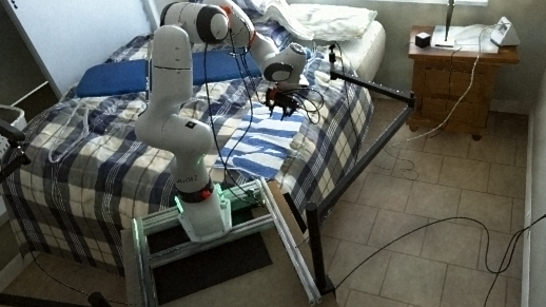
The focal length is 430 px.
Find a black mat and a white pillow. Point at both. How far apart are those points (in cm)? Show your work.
Black mat: pixel (191, 275), depth ≈ 138.1 cm
White pillow: pixel (329, 23), depth ≈ 264.9 cm
Offset across the image ≈ 142.5 cm
Depth offset = 264.9 - 138.1 = 126.8 cm
Distance = √(offset across the image² + depth offset²) = √(142.5² + 126.8²) = 190.7 cm
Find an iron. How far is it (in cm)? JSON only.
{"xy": [505, 39], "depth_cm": 252.4}
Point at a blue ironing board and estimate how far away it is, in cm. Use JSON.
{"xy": [123, 78], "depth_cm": 241.8}
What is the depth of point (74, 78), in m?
2.561
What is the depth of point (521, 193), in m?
2.584
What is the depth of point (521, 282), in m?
2.155
